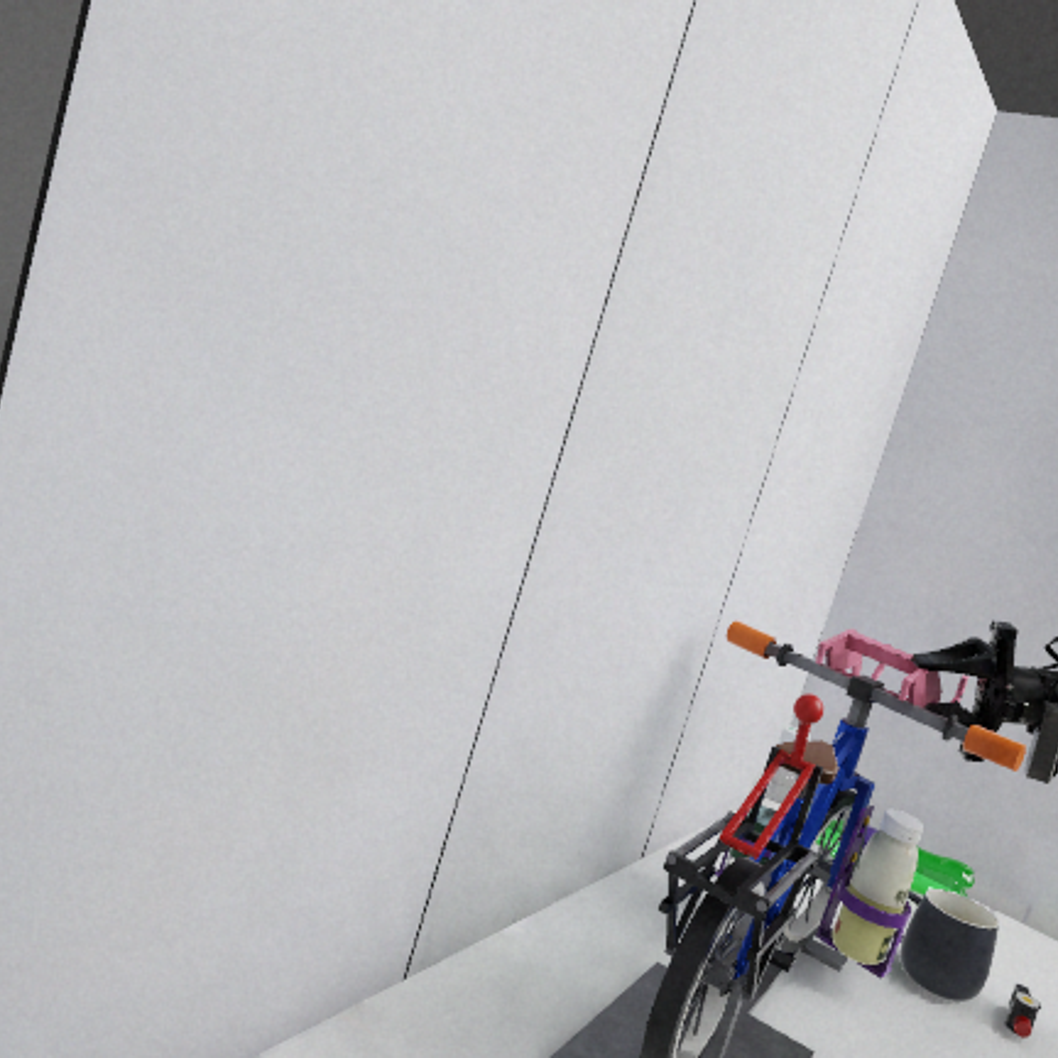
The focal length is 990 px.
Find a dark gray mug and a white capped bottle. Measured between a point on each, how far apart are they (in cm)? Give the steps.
Dark gray mug: pixel (944, 936), depth: about 103.8 cm
White capped bottle: pixel (880, 885), depth: about 96.5 cm
Gap across the image: about 11.6 cm
Depth gap = 103.8 - 96.5 = 7.3 cm
Total distance = sqrt(gap across the image^2 + depth gap^2) = sqrt(11.6^2 + 7.3^2) = 13.7 cm
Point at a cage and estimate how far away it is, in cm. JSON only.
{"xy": [877, 971], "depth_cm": 97.4}
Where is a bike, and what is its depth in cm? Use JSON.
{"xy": [672, 1020], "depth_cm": 69.1}
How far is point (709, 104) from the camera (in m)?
0.78
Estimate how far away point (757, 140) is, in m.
0.86
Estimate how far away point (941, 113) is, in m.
1.22
